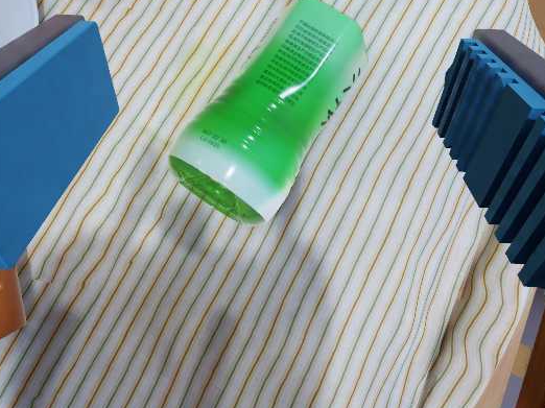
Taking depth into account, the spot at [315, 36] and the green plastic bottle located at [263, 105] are 5.0 centimetres apart.
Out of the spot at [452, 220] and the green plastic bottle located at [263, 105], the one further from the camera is the spot at [452, 220].
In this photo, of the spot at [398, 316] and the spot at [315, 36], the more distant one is the spot at [398, 316].
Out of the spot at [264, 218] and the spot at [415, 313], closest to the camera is the spot at [264, 218].
